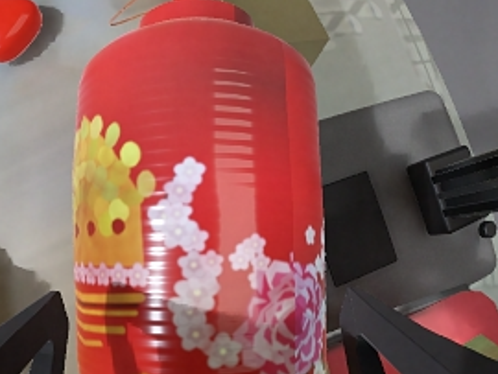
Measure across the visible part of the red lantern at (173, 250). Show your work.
Real size: about 9.3 cm
Edge pixels: (73, 253), (324, 247)
Size in the image = sqrt((324 - 73)^2 + (253 - 247)^2) = 251 px
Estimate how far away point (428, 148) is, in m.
0.828
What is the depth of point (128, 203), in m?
0.129
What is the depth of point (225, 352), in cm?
12.4
